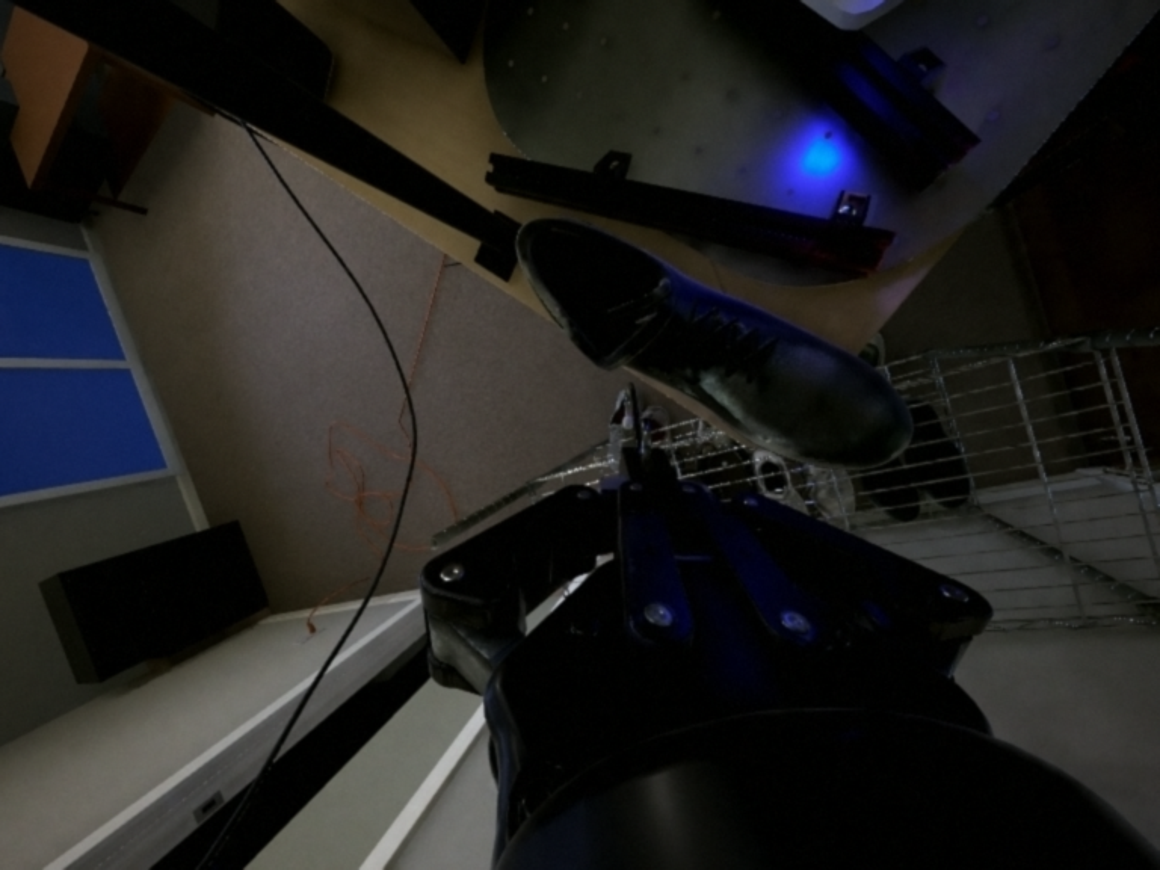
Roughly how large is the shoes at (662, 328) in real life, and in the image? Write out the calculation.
Actual size ≈ 28.9 cm
Endpoints: (518, 256), (904, 450)
Size in the image = √((904 - 518)² + (450 - 256)²) = 432 px
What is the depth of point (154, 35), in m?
0.14
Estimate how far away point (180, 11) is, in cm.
14.0
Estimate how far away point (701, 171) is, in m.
0.29
